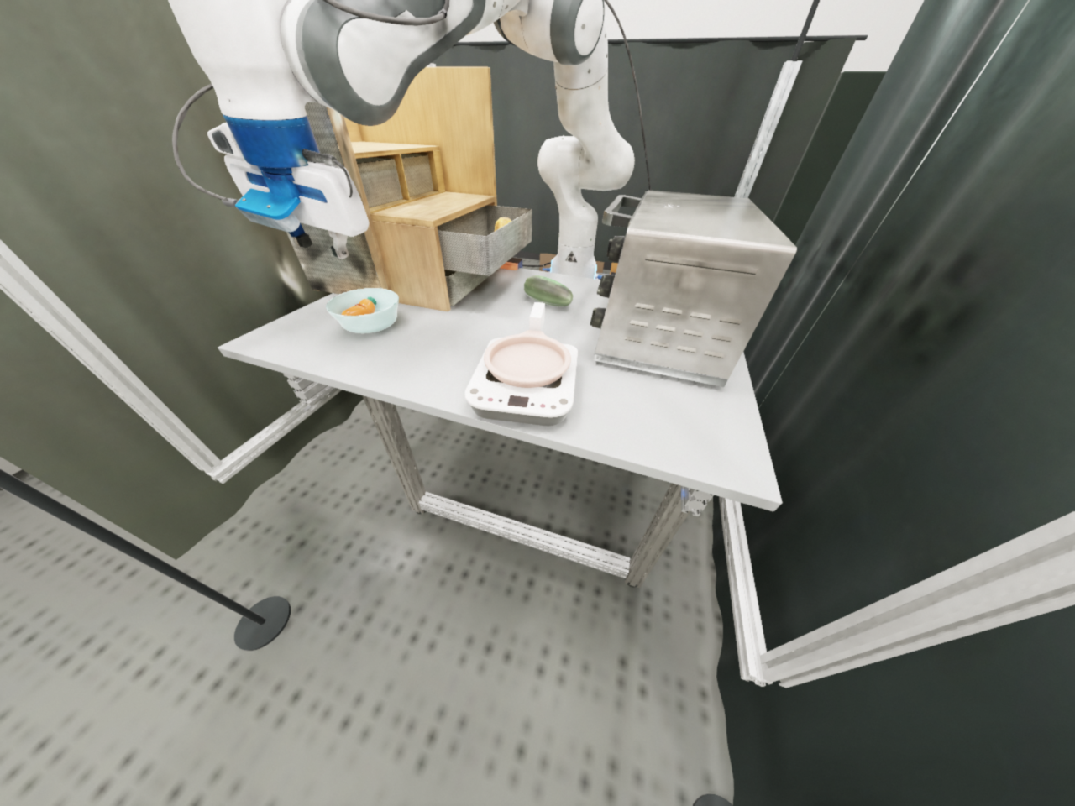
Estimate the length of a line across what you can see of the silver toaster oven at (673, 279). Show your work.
True span ~ 20.4 cm
Endpoints: (617, 268), (770, 300)
Apparent span = sqrt((770 - 617)**2 + (300 - 268)**2) = 156 px
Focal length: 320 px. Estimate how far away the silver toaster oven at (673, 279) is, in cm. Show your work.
Depth = focal length * true span / apparent span = 320 * 20.4 / 156 = 41.8 cm
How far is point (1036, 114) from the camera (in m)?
0.44
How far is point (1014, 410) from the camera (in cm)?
38.7
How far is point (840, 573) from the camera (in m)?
0.58
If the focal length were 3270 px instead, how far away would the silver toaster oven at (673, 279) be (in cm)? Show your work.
Depth = focal length * true span / apparent span = 3270 * 20.4 / 156 = 427.6 cm
